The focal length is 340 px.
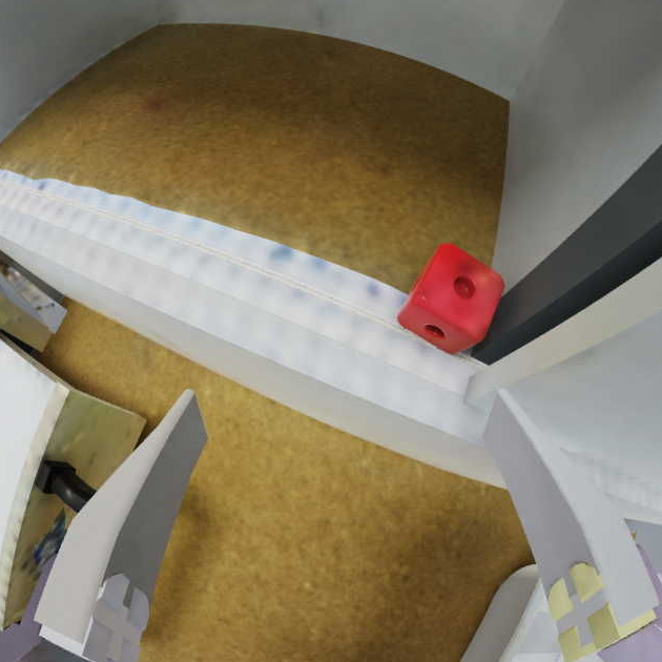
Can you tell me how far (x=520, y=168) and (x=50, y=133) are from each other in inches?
15.62

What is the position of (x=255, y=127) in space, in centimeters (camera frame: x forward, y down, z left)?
(21.5, -14.8, 5.4)

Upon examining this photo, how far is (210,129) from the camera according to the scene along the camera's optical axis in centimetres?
21.1

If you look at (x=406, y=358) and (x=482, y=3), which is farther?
(x=482, y=3)

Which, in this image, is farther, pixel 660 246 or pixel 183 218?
pixel 183 218

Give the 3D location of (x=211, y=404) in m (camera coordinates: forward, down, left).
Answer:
(0.377, 0.084, 0.140)

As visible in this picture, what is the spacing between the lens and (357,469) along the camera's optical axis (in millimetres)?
365

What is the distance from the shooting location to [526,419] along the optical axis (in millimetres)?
71

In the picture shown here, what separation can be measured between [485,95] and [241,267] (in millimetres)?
327

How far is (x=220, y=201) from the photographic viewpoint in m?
0.186

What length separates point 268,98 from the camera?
0.232 m

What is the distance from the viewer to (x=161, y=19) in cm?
30.4

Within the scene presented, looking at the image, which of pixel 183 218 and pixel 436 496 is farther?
pixel 436 496

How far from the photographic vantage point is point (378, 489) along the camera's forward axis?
0.358m

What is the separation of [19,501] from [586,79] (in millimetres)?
473

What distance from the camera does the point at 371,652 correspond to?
0.915ft

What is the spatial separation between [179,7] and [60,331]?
0.487 m
